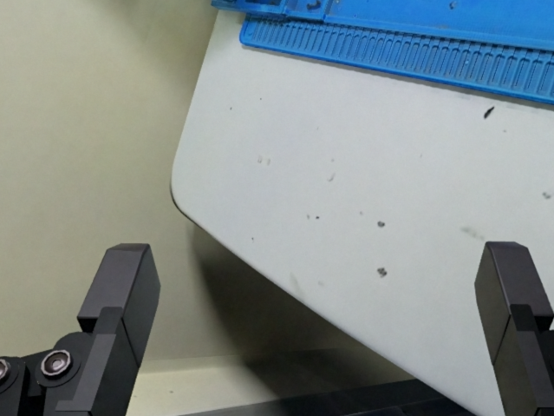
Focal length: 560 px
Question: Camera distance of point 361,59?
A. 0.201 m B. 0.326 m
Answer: B.

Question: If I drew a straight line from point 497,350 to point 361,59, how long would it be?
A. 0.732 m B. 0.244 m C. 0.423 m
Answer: B.

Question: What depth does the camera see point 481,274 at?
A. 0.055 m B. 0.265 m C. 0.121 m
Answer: C.

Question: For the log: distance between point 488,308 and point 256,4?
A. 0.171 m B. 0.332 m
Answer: B.

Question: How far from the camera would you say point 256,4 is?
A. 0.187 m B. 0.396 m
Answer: B.

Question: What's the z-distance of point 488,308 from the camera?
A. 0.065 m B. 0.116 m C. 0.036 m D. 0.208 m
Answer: B.

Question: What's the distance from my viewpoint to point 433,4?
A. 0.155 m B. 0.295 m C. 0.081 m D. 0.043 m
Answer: B.

